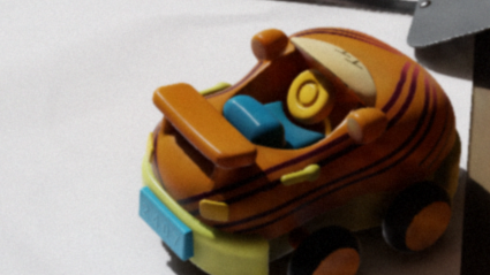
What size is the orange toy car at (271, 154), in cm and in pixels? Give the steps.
True size ≈ 11.8 cm
Edge pixels: (148, 135), (457, 184)
Size in pixels = sqrt((457 - 148)^2 + (184 - 135)^2) = 313 px
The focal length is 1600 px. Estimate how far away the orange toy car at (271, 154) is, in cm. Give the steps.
Depth = focal length * true size / size in pixels = 1600 * 11.8 / 313 = 60.3 cm
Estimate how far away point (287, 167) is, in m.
0.562
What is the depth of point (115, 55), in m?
0.692
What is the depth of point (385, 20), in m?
0.717
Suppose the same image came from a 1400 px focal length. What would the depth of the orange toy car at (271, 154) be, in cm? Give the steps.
Depth = focal length * true size / size in pixels = 1400 * 11.8 / 313 = 52.8 cm
